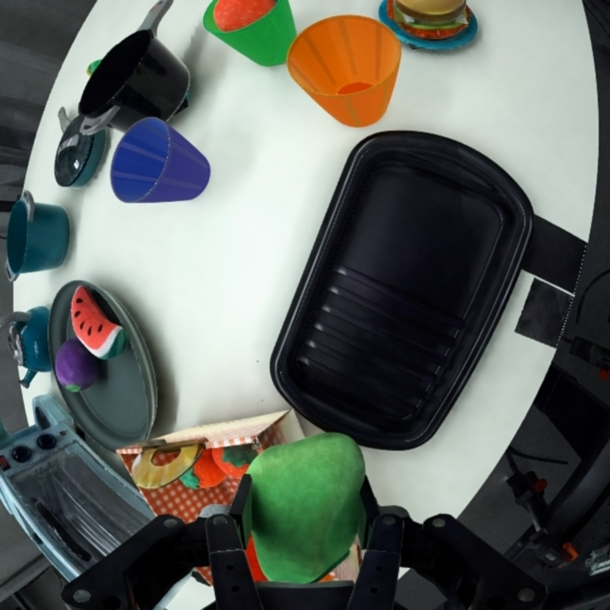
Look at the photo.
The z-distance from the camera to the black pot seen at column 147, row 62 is 0.190 m.
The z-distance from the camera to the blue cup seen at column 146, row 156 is 0.245 m.
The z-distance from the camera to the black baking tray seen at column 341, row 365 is 0.259 m.
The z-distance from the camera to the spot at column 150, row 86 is 0.211 m.
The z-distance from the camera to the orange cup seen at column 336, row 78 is 0.212 m.
